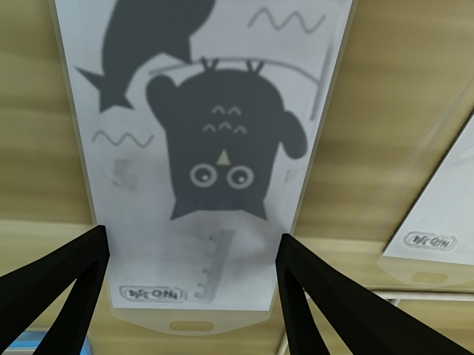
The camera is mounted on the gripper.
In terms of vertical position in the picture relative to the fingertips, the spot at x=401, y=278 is further down.
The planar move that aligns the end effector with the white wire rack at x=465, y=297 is 17.3cm right and 7.7cm down.
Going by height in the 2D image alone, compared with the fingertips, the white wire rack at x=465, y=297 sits lower.
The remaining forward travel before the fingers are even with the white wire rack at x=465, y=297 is 2.2cm.
